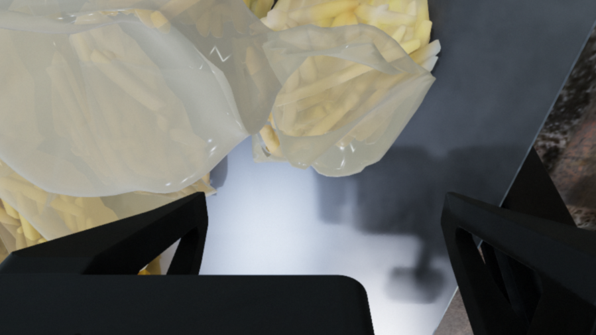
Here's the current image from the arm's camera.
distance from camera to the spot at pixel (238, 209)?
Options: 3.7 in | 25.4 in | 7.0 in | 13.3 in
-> 13.3 in
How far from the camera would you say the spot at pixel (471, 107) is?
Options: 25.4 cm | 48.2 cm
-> 25.4 cm
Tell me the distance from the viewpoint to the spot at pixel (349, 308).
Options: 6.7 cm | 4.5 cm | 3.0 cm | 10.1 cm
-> 6.7 cm
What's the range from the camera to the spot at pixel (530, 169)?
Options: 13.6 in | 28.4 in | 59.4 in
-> 28.4 in
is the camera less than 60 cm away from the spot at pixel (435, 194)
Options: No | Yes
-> Yes
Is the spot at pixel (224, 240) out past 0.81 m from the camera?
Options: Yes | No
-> No
